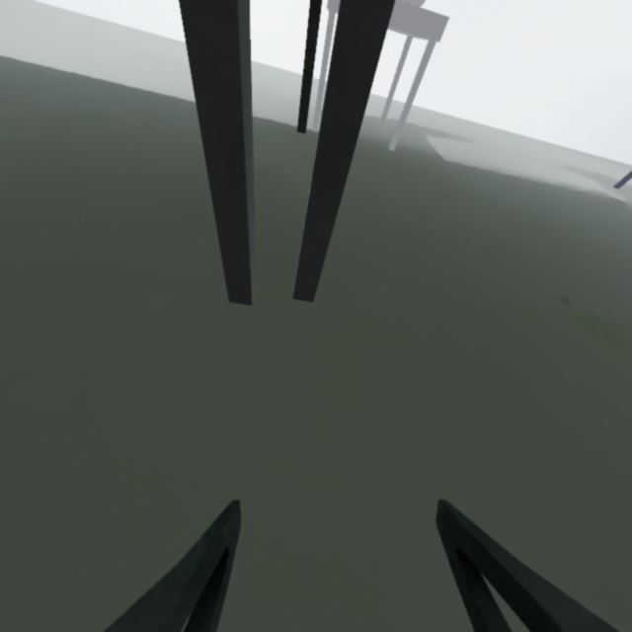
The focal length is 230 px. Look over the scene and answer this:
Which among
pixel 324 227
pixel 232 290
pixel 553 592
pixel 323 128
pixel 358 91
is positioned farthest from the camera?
pixel 232 290

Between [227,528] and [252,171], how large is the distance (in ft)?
1.025

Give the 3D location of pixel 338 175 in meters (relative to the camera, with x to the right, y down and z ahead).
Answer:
(0.026, -0.164, 0.268)

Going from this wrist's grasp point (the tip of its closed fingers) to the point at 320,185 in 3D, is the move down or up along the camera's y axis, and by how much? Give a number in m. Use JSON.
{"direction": "up", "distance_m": 0.246}

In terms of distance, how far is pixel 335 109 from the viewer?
0.222 m

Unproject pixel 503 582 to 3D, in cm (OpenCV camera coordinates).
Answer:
(5.6, 7.9, 6.9)

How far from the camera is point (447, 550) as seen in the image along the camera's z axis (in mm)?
96

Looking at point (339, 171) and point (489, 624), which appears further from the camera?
point (339, 171)

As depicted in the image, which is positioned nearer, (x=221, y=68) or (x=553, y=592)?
(x=553, y=592)

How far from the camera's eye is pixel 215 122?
21.0 cm

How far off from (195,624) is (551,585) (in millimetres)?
109

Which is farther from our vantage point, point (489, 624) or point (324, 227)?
point (324, 227)

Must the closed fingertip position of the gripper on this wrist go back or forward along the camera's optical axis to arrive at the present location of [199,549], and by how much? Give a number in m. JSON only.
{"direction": "back", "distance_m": 0.030}

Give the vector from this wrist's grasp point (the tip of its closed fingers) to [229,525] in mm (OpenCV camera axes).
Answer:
(-44, -6, -14)

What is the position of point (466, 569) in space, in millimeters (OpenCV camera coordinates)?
(57, 95, 87)

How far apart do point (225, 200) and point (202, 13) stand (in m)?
0.133

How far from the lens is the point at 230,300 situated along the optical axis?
1.325 ft

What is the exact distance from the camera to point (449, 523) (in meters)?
0.094

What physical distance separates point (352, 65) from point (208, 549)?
0.325 m

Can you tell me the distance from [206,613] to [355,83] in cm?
34.4

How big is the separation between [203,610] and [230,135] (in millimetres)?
307

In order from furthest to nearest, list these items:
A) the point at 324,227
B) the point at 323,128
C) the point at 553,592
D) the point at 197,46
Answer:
the point at 324,227, the point at 323,128, the point at 197,46, the point at 553,592

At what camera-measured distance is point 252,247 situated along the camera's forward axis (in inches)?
13.25

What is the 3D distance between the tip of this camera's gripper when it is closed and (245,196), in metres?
0.288

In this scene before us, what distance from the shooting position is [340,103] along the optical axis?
0.219 meters

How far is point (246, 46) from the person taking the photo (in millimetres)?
188

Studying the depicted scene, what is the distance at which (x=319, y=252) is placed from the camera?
1.159ft
